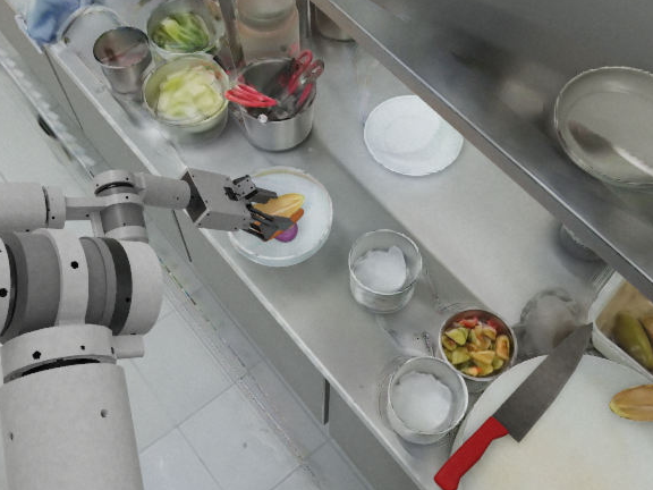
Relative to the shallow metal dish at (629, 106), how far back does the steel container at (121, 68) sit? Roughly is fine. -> About 0.5 meters further away.
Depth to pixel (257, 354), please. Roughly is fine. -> Roughly 2.1 meters from the viewpoint.
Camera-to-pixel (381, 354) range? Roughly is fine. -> That's 1.2 meters.
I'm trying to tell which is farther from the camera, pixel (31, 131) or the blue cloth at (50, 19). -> Pixel (31, 131), it's more distant.
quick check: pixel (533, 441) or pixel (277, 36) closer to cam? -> Pixel (533, 441), by the look of it.
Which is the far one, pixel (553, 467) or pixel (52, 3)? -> My answer is pixel (52, 3).
